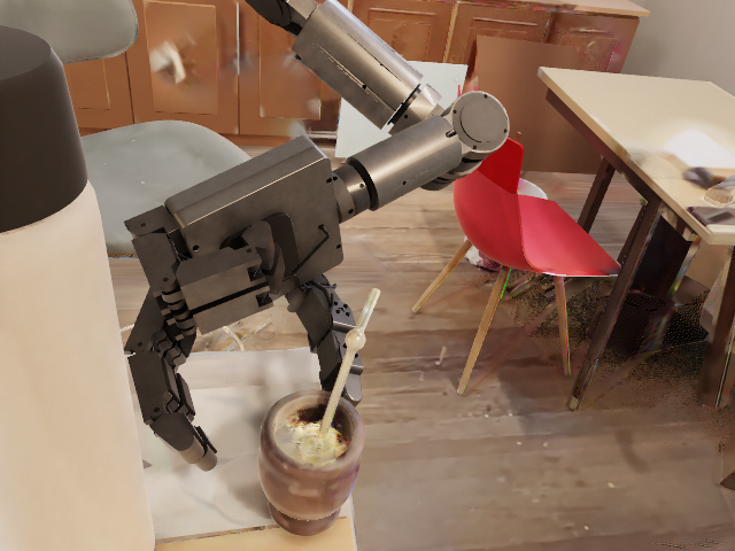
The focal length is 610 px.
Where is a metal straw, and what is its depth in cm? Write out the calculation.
Pixel: (353, 336)
Opposite edges: (322, 438), (372, 288)
Apparent span = sqrt((372 - 322)**2 + (438 - 288)**2) = 158 px
Real span ~ 11.1 cm
Distance = focal length * real span / apparent span = 610 * 11.1 / 158 = 42.9 cm
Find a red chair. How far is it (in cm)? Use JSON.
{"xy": [539, 225], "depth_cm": 186.3}
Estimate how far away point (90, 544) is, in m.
0.32
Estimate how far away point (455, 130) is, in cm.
53.8
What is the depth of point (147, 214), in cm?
42.9
